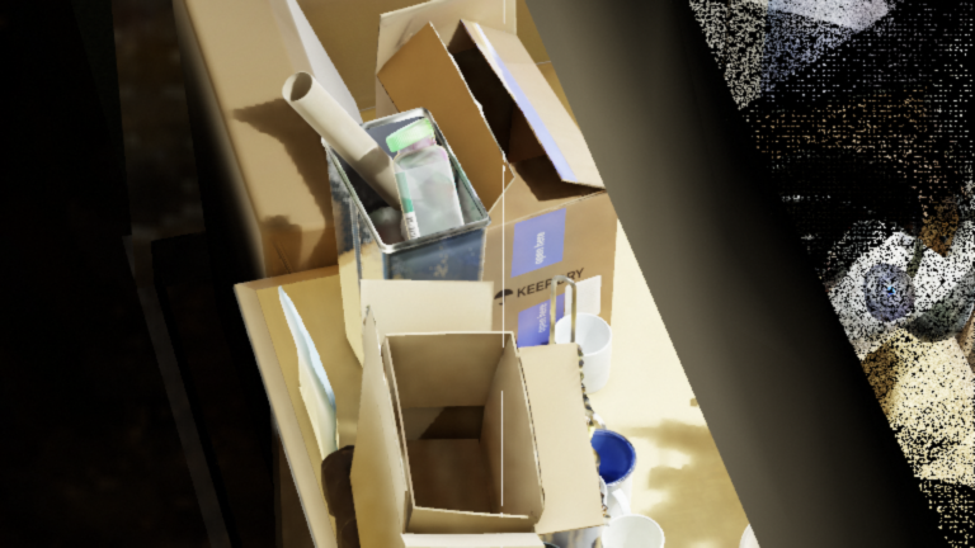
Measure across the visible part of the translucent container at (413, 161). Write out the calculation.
Actual span: about 7.1 cm
Edge pixels: (397, 189), (453, 176)
Span in pixels = sqrt((453 - 397)^2 + (189 - 176)^2) = 57 px
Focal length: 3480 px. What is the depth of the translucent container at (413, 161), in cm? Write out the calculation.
Distance from the camera = focal length * actual span / span in pixels = 3480 * 7.1 / 57 = 433.5 cm
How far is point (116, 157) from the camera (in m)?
6.043
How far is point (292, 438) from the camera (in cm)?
453.1
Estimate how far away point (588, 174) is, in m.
4.463
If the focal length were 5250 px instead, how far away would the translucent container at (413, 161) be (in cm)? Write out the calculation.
Distance from the camera = focal length * actual span / span in pixels = 5250 * 7.1 / 57 = 653.9 cm
